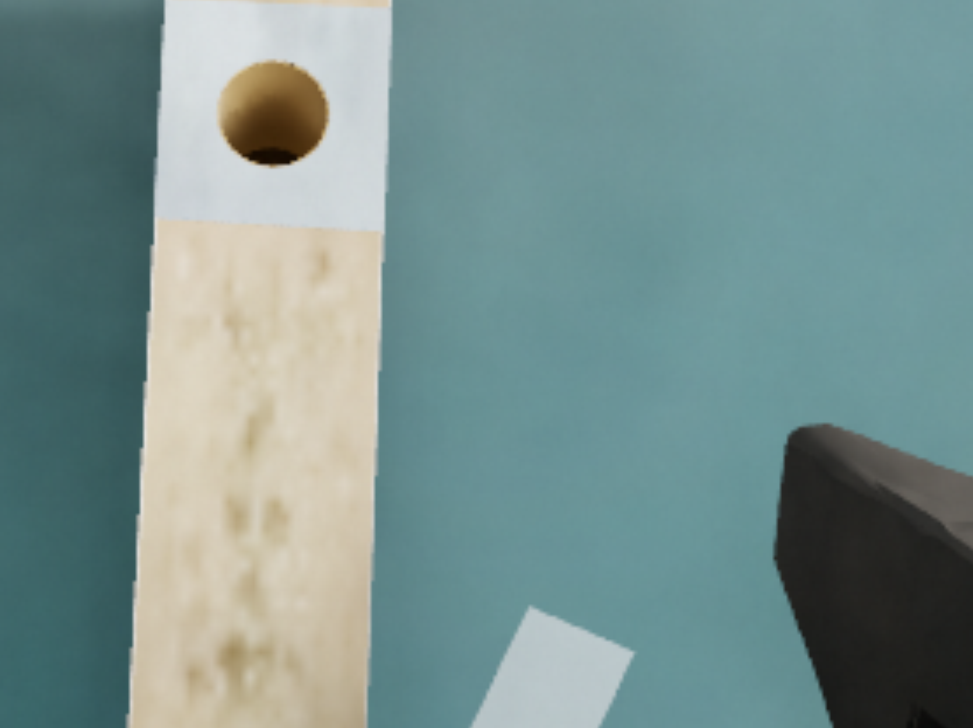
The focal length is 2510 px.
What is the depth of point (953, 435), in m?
0.233
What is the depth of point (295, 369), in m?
0.176
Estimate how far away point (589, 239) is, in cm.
23.6
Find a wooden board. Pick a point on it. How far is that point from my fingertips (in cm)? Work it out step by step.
Where the fingertips would meet: at (298, 508), depth ≈ 16.4 cm
Wooden board: at (264, 309), depth ≈ 17.7 cm
Ahead = object depth − fingertip depth = 17.7 − 16.4 = 1.3 cm
Right of the fingertips ≈ -0.3 cm
Down from the fingertips ≈ -1.4 cm
Total distance = √(ahead² + right² + down²) = √(1.3² + (-0.3)² + (-1.4)²) = 1.9 cm
